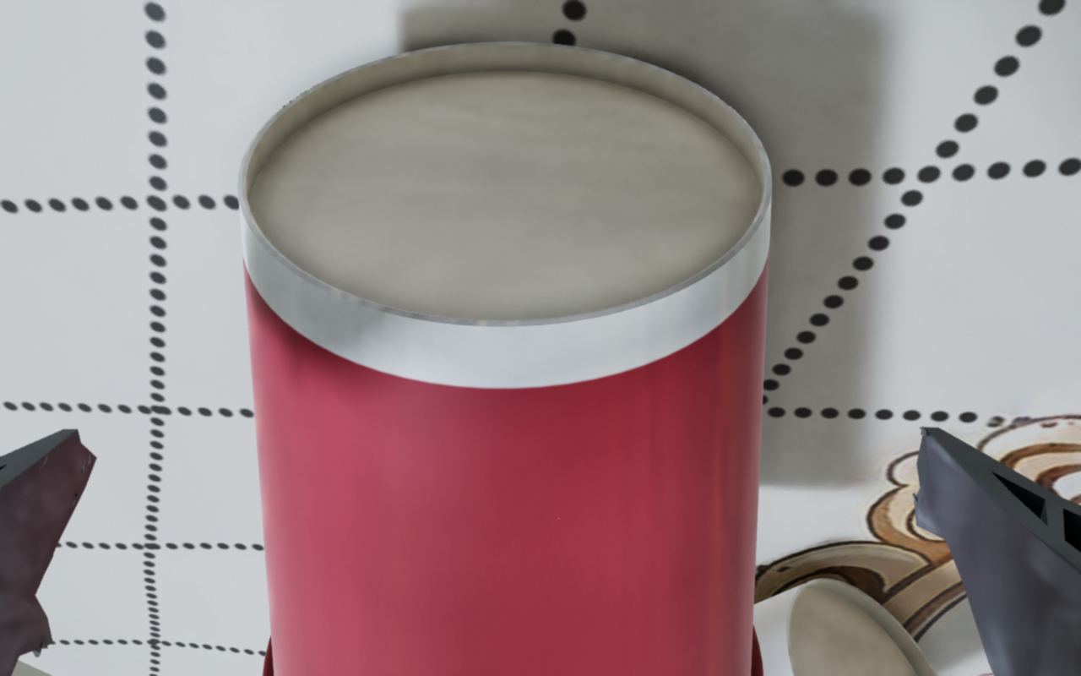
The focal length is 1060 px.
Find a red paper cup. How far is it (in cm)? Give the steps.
Location: (613, 239)
Endpoints: (251, 358), (764, 358)
Size in pixels = 764 − 251 = 513 px
Physical size ≈ 5.9 cm
Depth = focal length × physical size / size in pixels = 1060 × 5.9 / 513 = 12.2 cm
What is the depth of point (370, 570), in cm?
12.6
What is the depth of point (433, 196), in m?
0.126
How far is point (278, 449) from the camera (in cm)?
12.8
